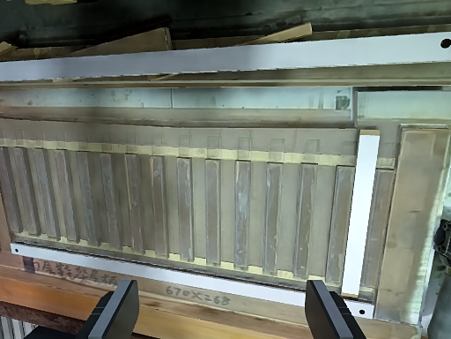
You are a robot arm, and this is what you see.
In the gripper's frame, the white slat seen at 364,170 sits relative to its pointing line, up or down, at 0.010 metres up.
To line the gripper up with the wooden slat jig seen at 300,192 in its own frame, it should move 0.106 metres to the right and 0.026 metres down.
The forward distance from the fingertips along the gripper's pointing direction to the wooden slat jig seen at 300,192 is 0.239 metres.
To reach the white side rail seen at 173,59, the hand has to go left.
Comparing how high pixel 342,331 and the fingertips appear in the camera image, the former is lower.
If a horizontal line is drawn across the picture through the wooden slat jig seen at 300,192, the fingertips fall below it.
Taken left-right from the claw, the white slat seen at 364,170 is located 0.180 metres to the right.
